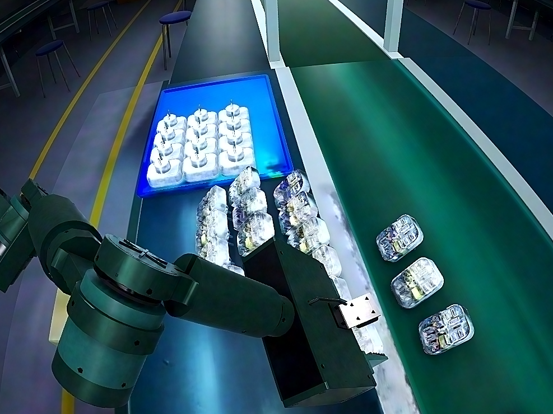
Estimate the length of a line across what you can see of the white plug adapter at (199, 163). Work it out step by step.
Real span ≈ 7.1 cm
Edges: (197, 148), (202, 180)
Span in the image = √((202 - 197)² + (180 - 148)²) = 32 px
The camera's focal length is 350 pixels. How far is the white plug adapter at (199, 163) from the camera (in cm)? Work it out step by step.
Distance from the camera = focal length · real span / span in the image = 350 · 7.1 / 32 = 77.7 cm
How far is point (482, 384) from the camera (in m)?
0.422
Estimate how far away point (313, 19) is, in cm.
165.4
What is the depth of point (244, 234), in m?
0.605
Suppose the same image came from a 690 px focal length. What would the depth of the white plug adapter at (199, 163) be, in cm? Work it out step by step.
Distance from the camera = focal length · real span / span in the image = 690 · 7.1 / 32 = 153.1 cm
